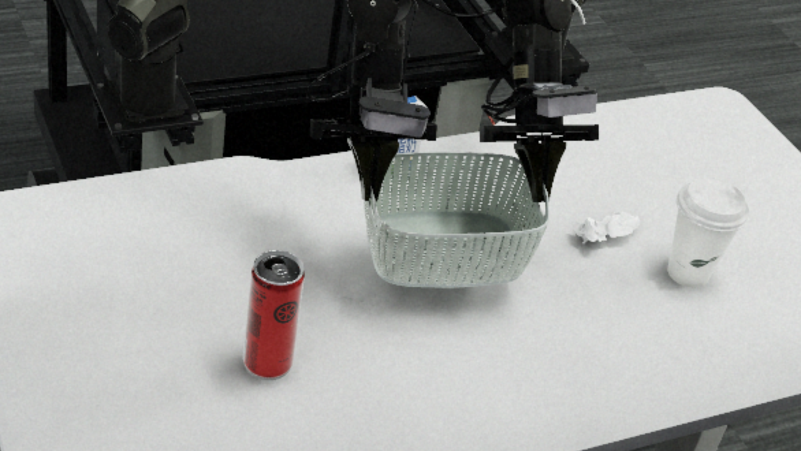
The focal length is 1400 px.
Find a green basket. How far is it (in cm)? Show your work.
Position in the image: (474, 254)
Edges: (366, 220), (549, 220)
Size in pixels = 549 - 366 = 183 px
Real size ≈ 21.8 cm
Distance from the camera = focal length × real size / size in pixels = 1400 × 21.8 / 183 = 166.8 cm
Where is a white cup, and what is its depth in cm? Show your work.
Position in the image: (701, 215)
Edges: (668, 274), (728, 183)
Size in pixels = √((728 - 668)² + (274 - 183)²) = 109 px
Real size ≈ 14.2 cm
Distance from the camera = focal length × real size / size in pixels = 1400 × 14.2 / 109 = 182.4 cm
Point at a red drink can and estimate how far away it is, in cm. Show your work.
Position in the image: (269, 336)
Edges: (247, 311), (299, 318)
Size in pixels = √((299 - 247)² + (318 - 311)²) = 52 px
Real size ≈ 5.7 cm
Distance from the camera = focal length × real size / size in pixels = 1400 × 5.7 / 52 = 153.5 cm
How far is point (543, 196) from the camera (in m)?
1.677
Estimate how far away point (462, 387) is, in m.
1.602
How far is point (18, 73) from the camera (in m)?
3.213
